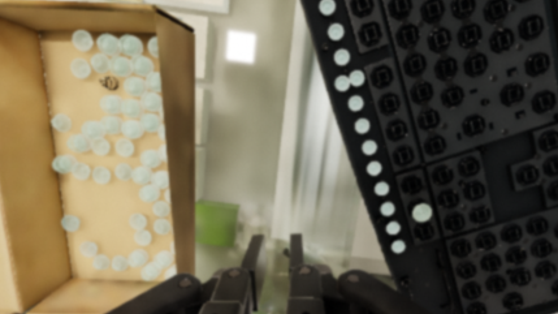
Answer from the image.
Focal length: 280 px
Q1. With depth held fixed, what translation aligns the gripper with pixel [344, 38]?
(1) 42 mm to the right, 125 mm up
(2) 42 mm to the left, 125 mm up
(3) 42 mm to the right, 125 mm down
(4) 42 mm to the left, 125 mm down
A1. (1) 42 mm to the right, 125 mm up

Q2. I need the approach-axis distance from the fingertips to pixel [344, 38].
(1) 113 mm
(2) 238 mm
(3) 26 mm
(4) 54 mm
A2. (4) 54 mm

